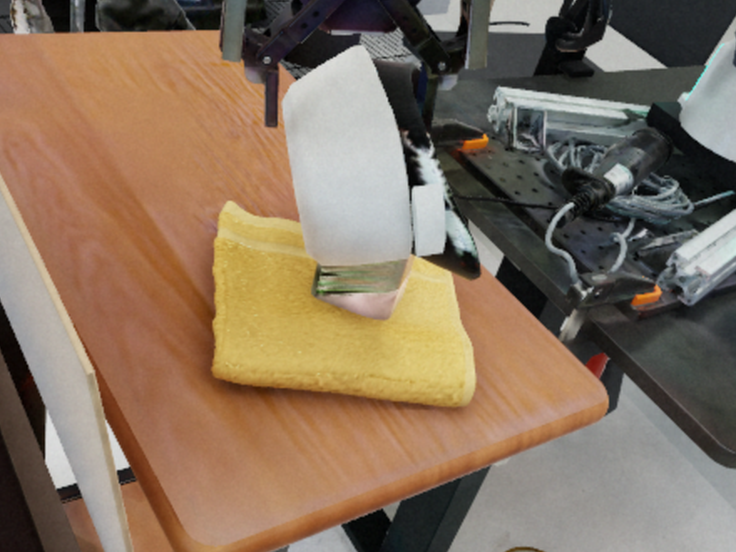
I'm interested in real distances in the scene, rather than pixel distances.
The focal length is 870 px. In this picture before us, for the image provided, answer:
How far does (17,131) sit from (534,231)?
0.489 m

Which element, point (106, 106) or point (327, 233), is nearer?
point (327, 233)

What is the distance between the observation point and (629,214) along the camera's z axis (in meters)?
0.906

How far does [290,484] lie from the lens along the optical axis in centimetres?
49.5

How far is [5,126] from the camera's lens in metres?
0.707

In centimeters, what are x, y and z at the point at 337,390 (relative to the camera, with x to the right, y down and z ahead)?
(-2.0, 7.4, 55.5)

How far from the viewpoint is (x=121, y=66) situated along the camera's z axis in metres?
0.837

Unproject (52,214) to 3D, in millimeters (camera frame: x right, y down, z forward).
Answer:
(-231, -45, 632)

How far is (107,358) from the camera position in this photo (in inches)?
21.07

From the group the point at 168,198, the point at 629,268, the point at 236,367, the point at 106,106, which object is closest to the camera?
the point at 236,367

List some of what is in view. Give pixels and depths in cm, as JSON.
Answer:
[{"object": "white curved shell", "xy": [382, 198], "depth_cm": 47.6}, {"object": "yellow towel", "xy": [420, 368], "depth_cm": 56.6}, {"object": "grey cable", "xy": [651, 209], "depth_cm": 88.3}, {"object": "black cylinder", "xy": [619, 173], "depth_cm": 91.3}]

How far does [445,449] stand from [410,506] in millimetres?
705

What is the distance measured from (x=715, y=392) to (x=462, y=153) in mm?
363

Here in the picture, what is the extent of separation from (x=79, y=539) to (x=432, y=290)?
79.7 cm

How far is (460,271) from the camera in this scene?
506 mm

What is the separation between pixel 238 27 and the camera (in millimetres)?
470

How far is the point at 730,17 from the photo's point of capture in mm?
1768
